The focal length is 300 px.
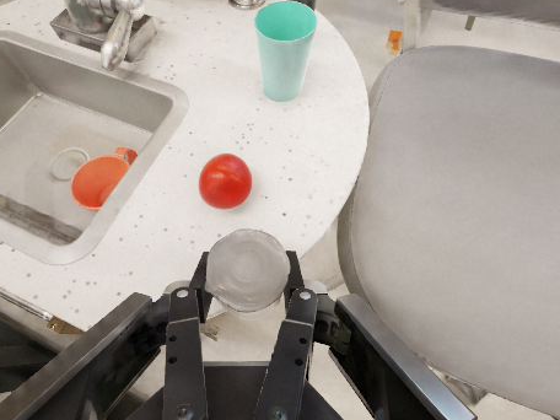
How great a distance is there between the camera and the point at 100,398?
4.03 inches

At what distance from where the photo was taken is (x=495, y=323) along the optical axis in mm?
302

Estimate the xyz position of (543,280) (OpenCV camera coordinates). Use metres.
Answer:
(0.260, 0.070, 0.315)

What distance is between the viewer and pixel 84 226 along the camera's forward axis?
0.285 metres

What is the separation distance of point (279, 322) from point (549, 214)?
0.555 meters

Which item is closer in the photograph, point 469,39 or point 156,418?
point 156,418

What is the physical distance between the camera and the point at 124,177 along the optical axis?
234mm

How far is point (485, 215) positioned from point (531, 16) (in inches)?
11.98

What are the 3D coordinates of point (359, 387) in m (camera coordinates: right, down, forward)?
(0.029, 0.068, 0.118)

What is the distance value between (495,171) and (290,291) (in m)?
0.340

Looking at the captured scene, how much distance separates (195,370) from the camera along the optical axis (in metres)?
0.090

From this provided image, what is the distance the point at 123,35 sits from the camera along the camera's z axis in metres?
0.253

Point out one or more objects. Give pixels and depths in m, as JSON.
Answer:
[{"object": "larger gray cylinder", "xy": [262, 262], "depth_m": 0.151}, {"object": "red fruit", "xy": [221, 190], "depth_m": 0.199}, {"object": "teal cup", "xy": [289, 47], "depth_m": 0.216}, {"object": "tap lever", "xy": [114, 50], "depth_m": 0.250}]

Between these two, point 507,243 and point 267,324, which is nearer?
point 507,243

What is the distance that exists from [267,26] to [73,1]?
0.177 meters

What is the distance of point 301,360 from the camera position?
3.77 inches

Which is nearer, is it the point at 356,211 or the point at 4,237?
the point at 4,237

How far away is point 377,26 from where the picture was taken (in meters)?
1.175
